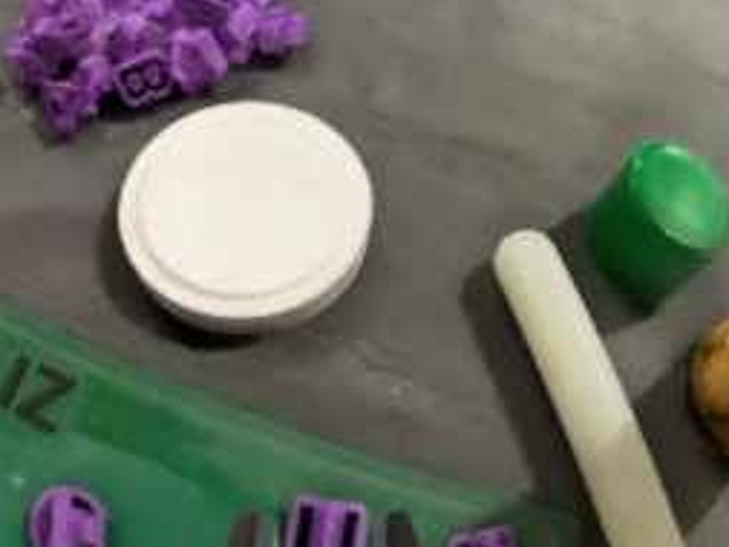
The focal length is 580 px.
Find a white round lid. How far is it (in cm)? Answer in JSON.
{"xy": [295, 214], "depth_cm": 22.2}
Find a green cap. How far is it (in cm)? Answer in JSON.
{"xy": [692, 220], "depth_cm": 20.0}
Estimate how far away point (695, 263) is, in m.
0.198
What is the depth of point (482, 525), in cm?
18.4
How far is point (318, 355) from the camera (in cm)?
21.5
